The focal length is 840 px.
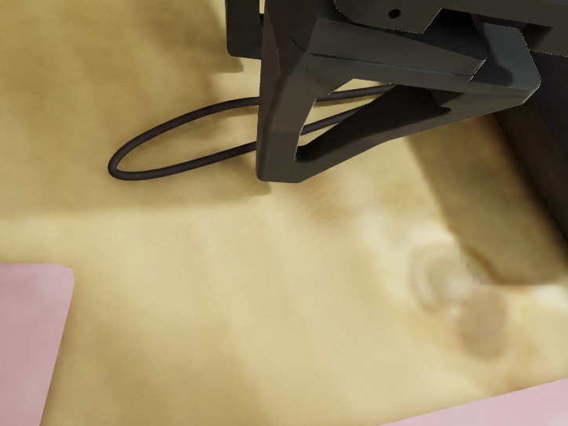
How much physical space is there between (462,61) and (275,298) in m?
0.091

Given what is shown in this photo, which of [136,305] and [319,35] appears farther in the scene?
[136,305]

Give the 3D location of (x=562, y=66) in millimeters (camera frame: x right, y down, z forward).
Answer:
(80, -42, 246)

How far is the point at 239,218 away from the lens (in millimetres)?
254

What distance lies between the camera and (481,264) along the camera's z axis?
0.252m

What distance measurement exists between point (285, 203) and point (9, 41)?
0.111m

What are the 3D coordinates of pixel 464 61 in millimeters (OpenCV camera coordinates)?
(39, -33, 184)

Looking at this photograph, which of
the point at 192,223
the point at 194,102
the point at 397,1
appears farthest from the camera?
the point at 194,102

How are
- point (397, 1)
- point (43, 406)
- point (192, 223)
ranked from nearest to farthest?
1. point (397, 1)
2. point (43, 406)
3. point (192, 223)

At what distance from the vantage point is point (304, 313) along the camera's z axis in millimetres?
240

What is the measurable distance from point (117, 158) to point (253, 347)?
2.84 inches

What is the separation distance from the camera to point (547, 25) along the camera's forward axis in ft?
0.561

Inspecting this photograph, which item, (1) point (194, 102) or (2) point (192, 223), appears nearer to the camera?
(2) point (192, 223)

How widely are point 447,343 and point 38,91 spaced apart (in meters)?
0.152

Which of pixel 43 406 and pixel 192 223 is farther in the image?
pixel 192 223

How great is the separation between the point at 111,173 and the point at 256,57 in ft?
0.201

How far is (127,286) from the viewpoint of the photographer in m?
0.240

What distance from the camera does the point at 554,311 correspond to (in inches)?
9.69

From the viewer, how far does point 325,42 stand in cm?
17.0

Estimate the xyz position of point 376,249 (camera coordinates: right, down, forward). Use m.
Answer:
(0.028, 0.011, 0.252)

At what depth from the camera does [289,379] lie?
0.229 meters

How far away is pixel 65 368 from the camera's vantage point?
22.6 cm

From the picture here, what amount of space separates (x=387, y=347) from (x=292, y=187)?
5.8 cm
